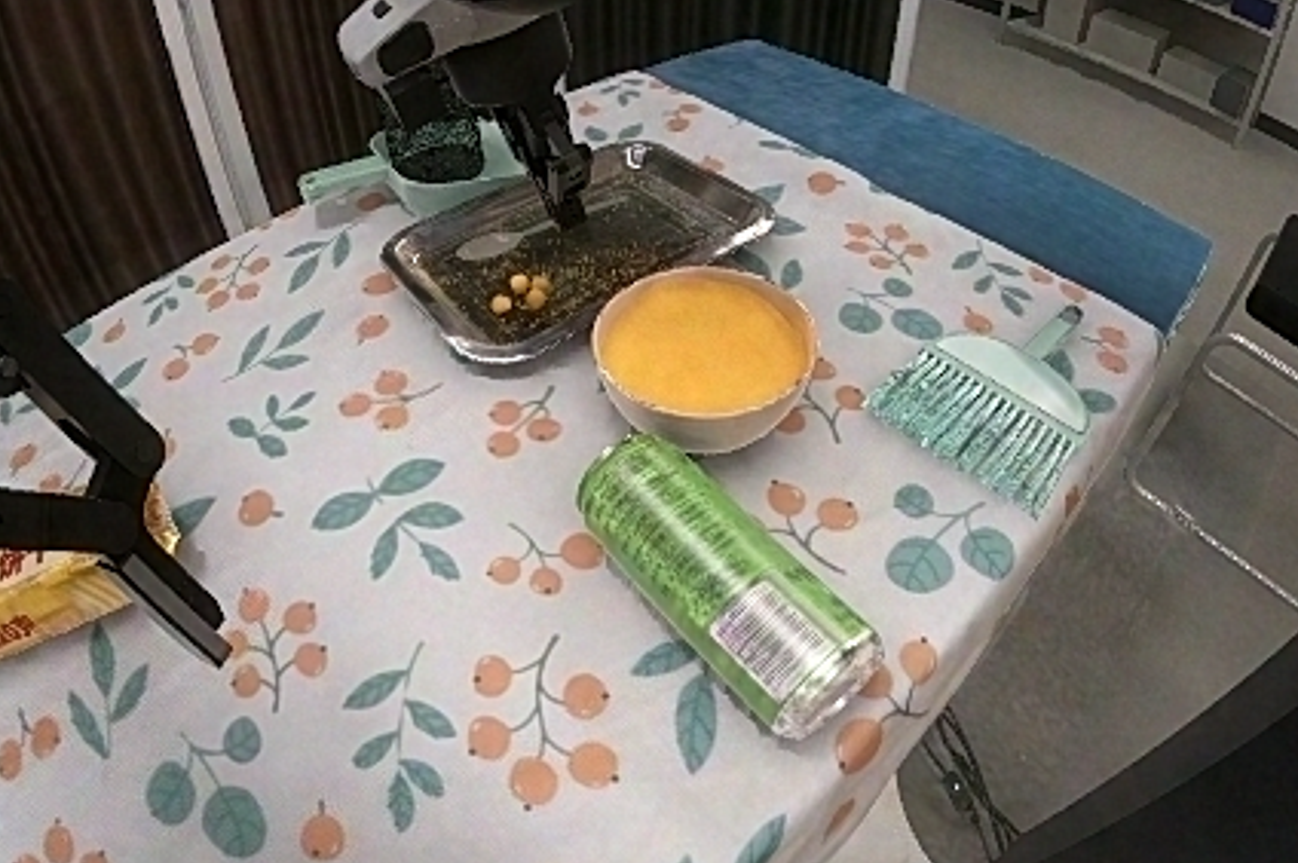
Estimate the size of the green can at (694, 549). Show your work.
Physical size ≈ 15.2 cm
Edges: (600, 455), (847, 703)
Size in pixels = √((847 - 600)² + (703 - 455)²) = 350 px
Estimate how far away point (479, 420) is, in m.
0.413
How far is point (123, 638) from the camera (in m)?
0.287
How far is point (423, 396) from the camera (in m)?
0.424
